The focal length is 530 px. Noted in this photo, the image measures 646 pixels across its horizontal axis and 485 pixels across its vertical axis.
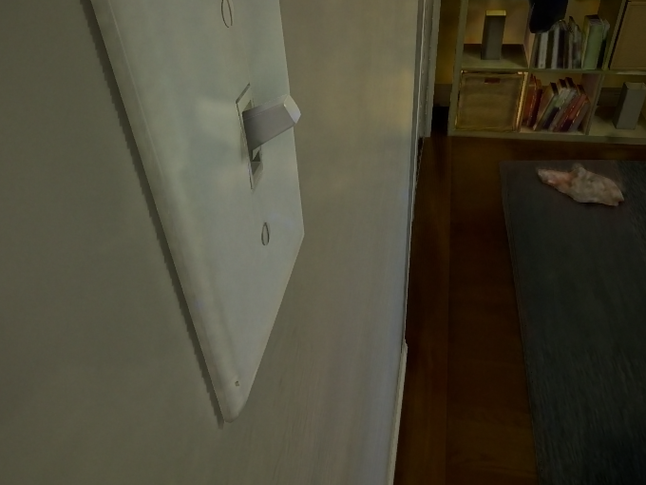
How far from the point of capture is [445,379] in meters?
1.67

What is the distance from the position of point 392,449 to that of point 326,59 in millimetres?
1274

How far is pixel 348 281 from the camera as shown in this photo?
1.189ft

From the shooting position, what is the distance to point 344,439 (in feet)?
1.34

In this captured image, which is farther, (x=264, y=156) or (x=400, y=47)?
(x=400, y=47)

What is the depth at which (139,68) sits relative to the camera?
0.268 ft

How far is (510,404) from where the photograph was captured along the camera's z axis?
1582mm

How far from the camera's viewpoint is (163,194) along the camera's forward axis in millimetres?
95

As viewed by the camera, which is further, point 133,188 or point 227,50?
point 227,50

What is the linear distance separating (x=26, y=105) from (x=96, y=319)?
34 mm

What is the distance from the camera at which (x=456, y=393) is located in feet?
5.33

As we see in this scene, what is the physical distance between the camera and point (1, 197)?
63 mm

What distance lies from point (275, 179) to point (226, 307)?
0.161 ft

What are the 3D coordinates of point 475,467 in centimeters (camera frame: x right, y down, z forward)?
(41.5, 61.2, 143.6)

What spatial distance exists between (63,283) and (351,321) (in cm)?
32.9

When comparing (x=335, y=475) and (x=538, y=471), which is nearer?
(x=335, y=475)

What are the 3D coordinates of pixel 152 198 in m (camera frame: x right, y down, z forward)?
(-0.032, -0.008, 0.098)

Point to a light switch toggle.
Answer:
(272, 125)
